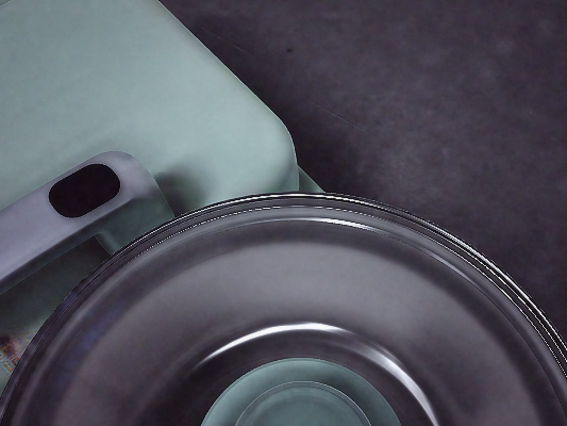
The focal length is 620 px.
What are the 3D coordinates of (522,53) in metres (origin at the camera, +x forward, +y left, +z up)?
(0.399, -0.156, 0.103)

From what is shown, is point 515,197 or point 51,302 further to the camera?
point 515,197

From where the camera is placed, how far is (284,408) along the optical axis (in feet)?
0.387

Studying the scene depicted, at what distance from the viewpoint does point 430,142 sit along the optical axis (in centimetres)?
36.9

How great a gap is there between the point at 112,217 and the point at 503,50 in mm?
296

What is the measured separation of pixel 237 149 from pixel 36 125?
0.087 m

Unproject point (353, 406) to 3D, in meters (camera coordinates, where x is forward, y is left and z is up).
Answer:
(0.119, -0.013, -0.037)

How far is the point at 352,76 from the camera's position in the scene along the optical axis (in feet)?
1.286

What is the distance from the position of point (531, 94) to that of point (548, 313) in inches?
5.64

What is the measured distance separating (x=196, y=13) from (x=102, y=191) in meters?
0.241

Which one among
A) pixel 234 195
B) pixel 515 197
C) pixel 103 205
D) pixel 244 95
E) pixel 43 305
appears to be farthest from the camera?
pixel 515 197

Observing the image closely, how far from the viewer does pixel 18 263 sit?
0.653ft

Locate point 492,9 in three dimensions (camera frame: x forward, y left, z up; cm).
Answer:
(41.7, -14.1, 13.8)

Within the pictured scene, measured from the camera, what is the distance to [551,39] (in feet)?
1.327

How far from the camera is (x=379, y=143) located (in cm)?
36.9

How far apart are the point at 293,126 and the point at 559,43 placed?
0.187 m

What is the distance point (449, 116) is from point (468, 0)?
100 millimetres

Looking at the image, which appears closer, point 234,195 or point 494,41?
point 234,195

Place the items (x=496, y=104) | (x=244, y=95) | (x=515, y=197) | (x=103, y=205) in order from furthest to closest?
(x=496, y=104)
(x=515, y=197)
(x=244, y=95)
(x=103, y=205)

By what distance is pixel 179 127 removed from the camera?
26.6cm

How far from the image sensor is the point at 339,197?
0.605ft

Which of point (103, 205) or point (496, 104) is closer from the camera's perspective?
point (103, 205)

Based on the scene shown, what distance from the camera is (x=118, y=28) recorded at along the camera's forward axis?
29.2 centimetres
